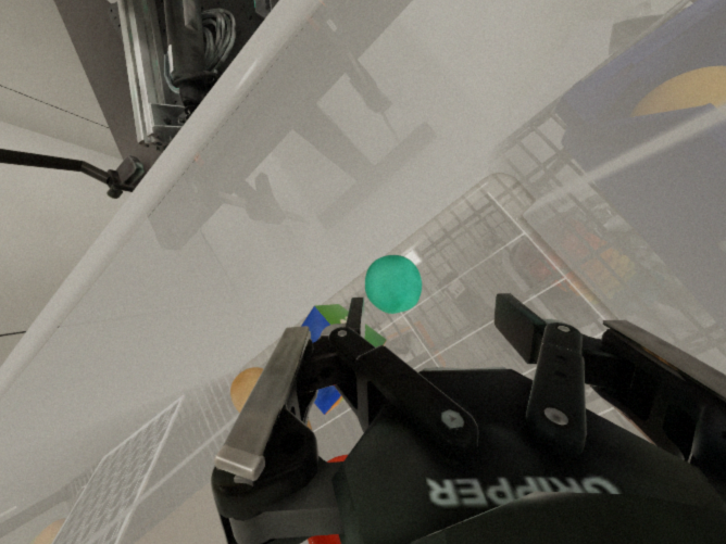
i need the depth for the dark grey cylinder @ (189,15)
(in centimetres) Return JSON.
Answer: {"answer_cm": 31.6}
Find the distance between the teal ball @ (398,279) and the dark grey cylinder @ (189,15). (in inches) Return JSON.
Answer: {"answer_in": 17.2}
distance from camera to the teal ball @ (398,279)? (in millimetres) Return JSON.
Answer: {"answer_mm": 258}
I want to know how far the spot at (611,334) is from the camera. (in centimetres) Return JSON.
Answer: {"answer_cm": 9.9}
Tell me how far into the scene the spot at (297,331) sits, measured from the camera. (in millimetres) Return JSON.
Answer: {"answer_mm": 107}
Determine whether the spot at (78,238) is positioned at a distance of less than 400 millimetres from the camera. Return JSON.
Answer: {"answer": false}
